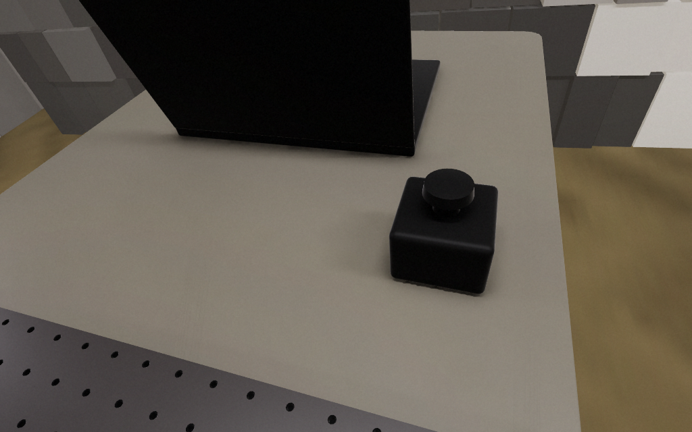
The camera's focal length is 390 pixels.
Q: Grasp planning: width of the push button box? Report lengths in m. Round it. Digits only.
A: 0.08
